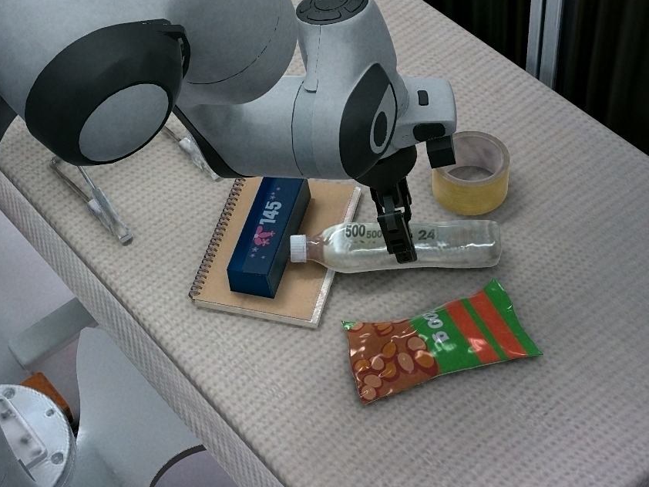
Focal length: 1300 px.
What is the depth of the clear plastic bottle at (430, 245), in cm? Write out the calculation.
Real size ≈ 21.8 cm
Edge pixels: (306, 248), (501, 244)
Size in the image = sqrt((501 - 306)^2 + (248 - 244)^2) = 195 px
Distance = focal length * real size / size in the image = 1300 * 21.8 / 195 = 145.3 cm
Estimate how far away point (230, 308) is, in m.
1.469
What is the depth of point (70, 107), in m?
0.806
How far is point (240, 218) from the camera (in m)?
1.550
